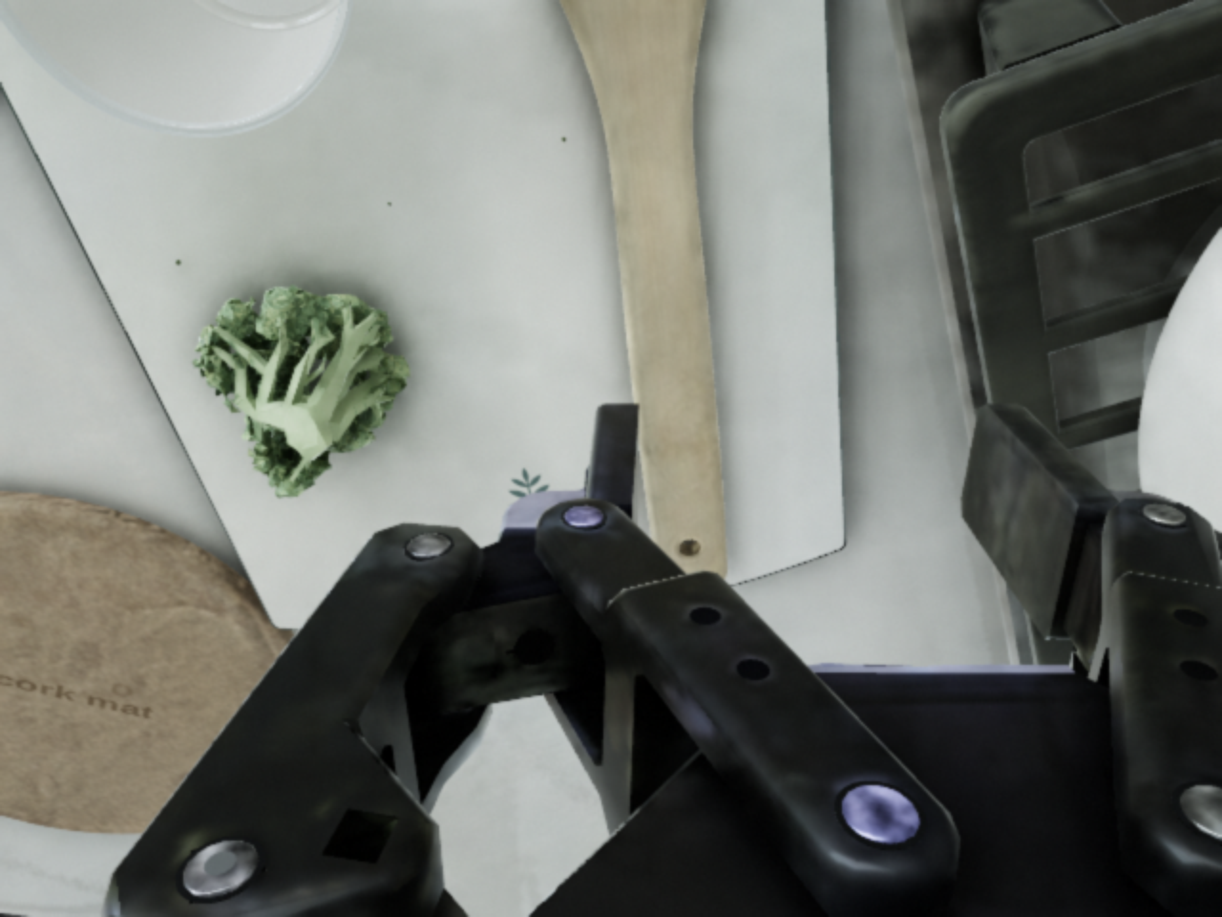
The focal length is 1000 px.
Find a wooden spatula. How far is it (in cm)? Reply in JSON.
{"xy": [655, 178], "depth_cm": 27.1}
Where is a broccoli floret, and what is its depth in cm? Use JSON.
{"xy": [300, 421], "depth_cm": 28.2}
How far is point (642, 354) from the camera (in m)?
0.302
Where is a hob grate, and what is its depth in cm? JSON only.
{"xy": [1058, 75], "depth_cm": 22.8}
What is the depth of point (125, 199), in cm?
27.7
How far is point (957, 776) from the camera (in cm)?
8.7
